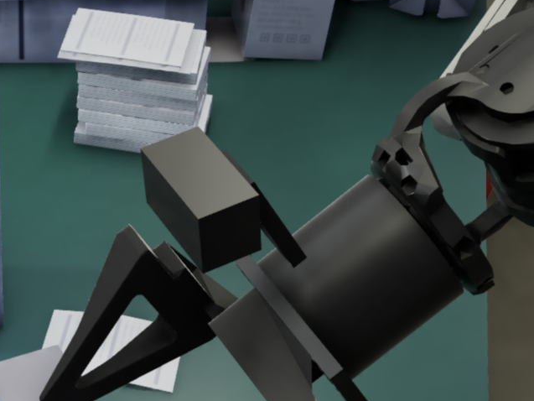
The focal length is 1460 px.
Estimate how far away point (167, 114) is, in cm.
102.5
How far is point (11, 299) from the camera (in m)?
0.94
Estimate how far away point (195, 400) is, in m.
0.87
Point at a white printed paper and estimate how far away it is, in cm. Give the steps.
Pixel: (147, 44)
Endpoints: (69, 29), (187, 45)
Span in the image = √((187 − 69)² + (45 − 29)²) = 119 px
Real span ≈ 8.4 cm
Distance = focal length × real span ÷ span in the image = 1460 × 8.4 ÷ 119 = 103.1 cm
